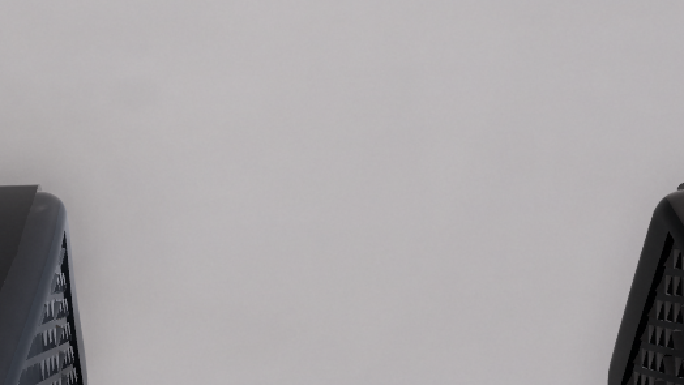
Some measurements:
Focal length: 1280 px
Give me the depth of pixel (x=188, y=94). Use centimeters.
12.6 cm
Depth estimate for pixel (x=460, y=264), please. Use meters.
0.135 m
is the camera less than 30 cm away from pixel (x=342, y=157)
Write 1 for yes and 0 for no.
1
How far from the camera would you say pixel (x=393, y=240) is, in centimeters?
13.3 cm
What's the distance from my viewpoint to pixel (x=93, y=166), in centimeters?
12.7 cm
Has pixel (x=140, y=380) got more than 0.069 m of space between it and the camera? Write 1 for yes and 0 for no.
1
